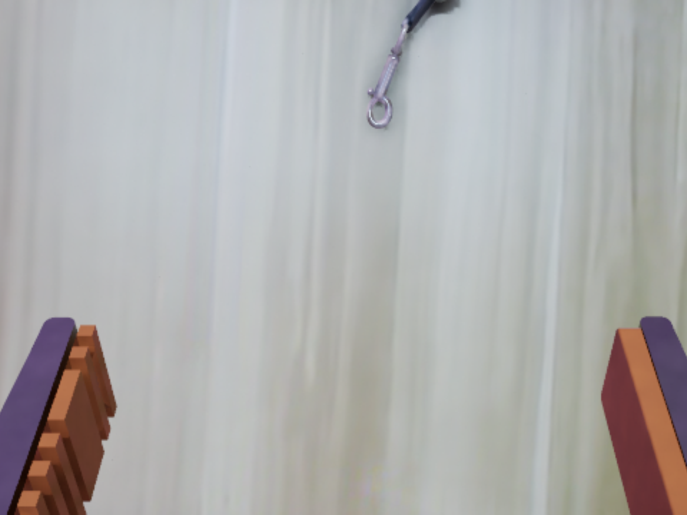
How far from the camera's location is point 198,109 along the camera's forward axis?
469 millimetres

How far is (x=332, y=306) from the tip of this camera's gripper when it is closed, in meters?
0.342

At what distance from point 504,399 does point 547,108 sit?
15.1 centimetres

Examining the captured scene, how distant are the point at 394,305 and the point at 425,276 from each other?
2.2 centimetres

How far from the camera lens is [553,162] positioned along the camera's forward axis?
1.542 feet

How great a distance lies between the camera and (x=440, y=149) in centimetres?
47.0

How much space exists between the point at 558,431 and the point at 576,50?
196 mm

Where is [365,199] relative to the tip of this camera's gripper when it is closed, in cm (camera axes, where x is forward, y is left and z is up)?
(34.3, -0.9, 4.4)

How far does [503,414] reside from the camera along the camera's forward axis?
1.531 ft

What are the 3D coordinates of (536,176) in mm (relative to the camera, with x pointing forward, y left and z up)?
(470, -99, 41)

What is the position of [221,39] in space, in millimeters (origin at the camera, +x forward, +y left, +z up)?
(470, 62, 111)

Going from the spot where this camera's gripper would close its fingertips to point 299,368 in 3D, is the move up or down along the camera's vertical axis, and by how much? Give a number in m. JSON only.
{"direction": "down", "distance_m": 0.042}

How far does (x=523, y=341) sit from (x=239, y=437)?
152mm

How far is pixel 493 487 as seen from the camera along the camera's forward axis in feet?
1.528

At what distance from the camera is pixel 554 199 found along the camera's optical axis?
0.470 meters

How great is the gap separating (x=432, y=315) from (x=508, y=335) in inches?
1.58

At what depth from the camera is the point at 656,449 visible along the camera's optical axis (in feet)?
0.343

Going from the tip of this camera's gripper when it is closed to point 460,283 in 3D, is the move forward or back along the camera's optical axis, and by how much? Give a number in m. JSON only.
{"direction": "forward", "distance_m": 0.342}

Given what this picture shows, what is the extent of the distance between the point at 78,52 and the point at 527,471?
0.312m

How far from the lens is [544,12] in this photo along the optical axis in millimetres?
472

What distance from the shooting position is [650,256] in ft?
1.539

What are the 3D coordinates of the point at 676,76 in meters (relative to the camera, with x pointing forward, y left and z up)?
(0.472, -0.172, 0.094)
